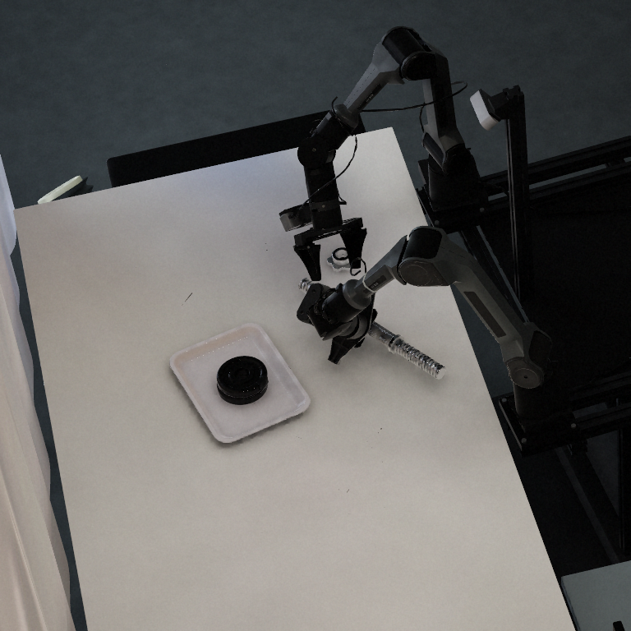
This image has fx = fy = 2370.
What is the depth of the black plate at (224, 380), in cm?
441.5
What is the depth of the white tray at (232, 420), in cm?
462.1
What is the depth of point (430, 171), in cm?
462.2
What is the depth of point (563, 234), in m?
4.651
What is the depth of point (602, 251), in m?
4.607
